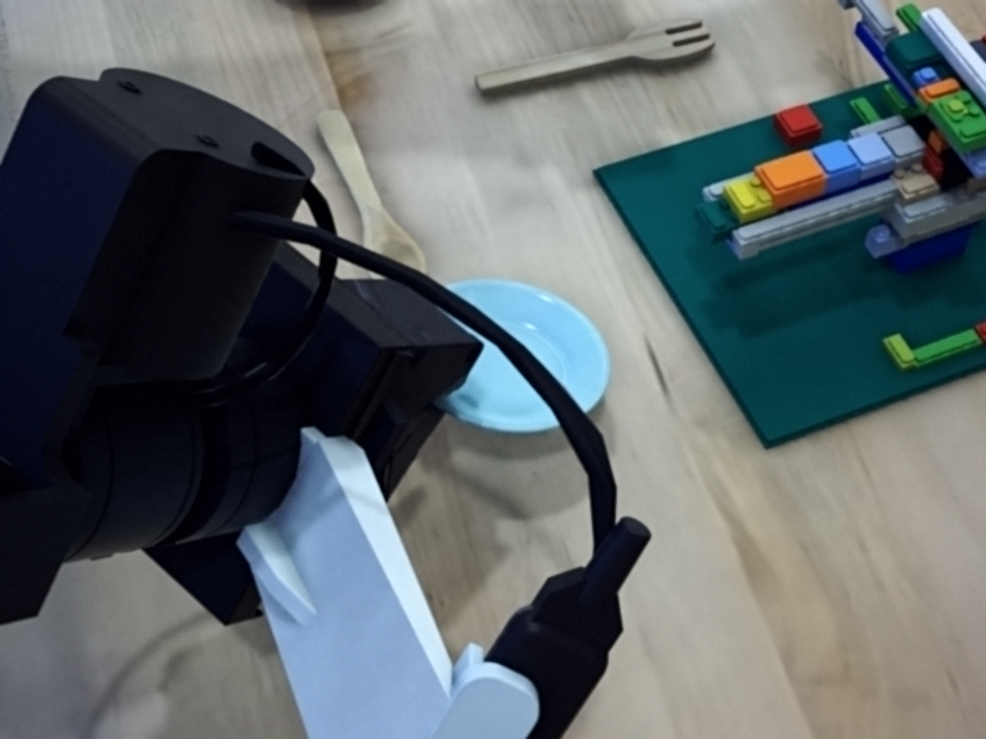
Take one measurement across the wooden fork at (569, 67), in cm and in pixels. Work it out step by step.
Actual span ≈ 11.3 cm
Edges: (478, 90), (709, 32)
Span in the image = √((709 - 478)² + (90 - 32)²) = 238 px
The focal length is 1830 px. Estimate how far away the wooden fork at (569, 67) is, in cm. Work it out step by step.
Depth = focal length · actual span / span in the image = 1830 · 11.3 / 238 = 86.9 cm
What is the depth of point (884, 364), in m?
0.738
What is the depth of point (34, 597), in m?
0.434
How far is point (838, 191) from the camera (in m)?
0.718
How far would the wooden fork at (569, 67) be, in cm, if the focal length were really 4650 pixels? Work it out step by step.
Depth = focal length · actual span / span in the image = 4650 · 11.3 / 238 = 220.8 cm
